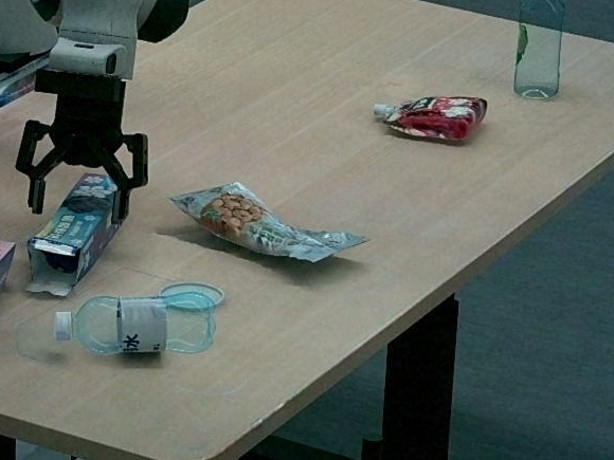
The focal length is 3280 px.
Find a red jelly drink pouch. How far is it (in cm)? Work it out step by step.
Location: (458, 124)
Endpoints: (386, 117), (483, 117)
Span in pixels = 483 - 386 = 97 px
Physical span ≈ 12.4 cm
Depth = focal length · physical span / span in pixels = 3280 · 12.4 / 97 = 419.3 cm
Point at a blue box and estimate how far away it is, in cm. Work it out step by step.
Location: (86, 228)
Endpoints: (51, 220), (98, 258)
Span in pixels = √((98 - 51)² + (258 - 220)²) = 60 px
Physical span ≈ 6.9 cm
Depth = focal length · physical span / span in pixels = 3280 · 6.9 / 60 = 377.2 cm
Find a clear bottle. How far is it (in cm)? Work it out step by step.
Location: (535, 53)
Endpoints: (517, 40), (561, 44)
Span in pixels = √((561 - 517)² + (44 - 40)²) = 44 px
Physical span ≈ 5.5 cm
Depth = focal length · physical span / span in pixels = 3280 · 5.5 / 44 = 410.0 cm
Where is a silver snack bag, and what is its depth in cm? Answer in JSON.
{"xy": [228, 208], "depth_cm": 373.0}
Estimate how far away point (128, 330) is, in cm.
341.8
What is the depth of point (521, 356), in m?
5.150
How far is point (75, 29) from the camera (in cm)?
363.5
